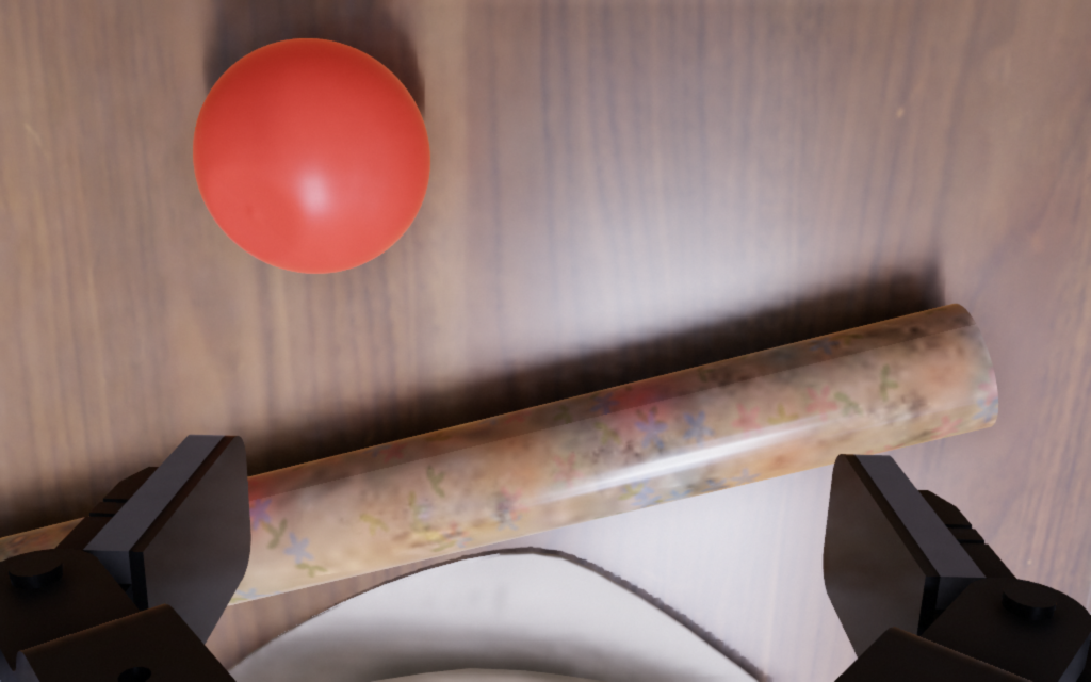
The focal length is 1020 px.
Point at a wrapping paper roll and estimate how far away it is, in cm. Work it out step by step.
Position in the image: (627, 460)
Opposite edges: (588, 393), (616, 514)
Size in the image = √((616 − 588)² + (514 − 393)²) = 124 px
Physical size ≈ 3.7 cm
Distance from the camera = focal length × physical size / size in the image = 1020 × 3.7 / 124 = 30.4 cm
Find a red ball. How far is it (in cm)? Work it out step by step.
Position in the image: (331, 160)
Opposite edges: (226, 70), (396, 240)
Size in the image = √((396 − 226)² + (240 − 70)²) = 240 px
Physical size ≈ 6.0 cm
Distance from the camera = focal length × physical size / size in the image = 1020 × 6.0 / 240 = 25.5 cm
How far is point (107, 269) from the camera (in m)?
0.318
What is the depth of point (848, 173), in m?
0.306
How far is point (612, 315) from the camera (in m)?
0.320
